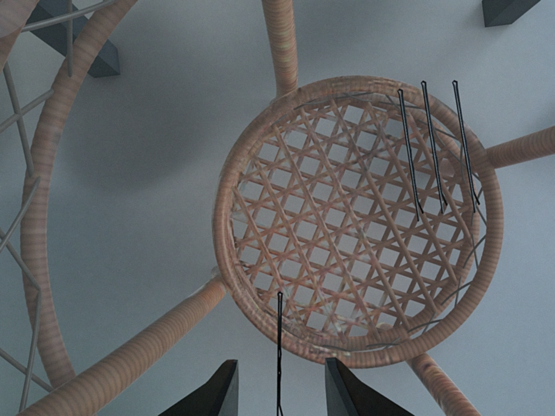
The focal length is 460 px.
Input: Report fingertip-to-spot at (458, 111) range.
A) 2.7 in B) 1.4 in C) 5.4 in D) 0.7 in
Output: C)
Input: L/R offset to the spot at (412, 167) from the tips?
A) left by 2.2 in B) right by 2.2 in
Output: B)
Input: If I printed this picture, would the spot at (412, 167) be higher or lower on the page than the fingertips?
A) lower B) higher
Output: B)
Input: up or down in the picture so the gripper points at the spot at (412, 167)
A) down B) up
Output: B)
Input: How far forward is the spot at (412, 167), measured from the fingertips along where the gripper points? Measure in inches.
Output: 0.4 in
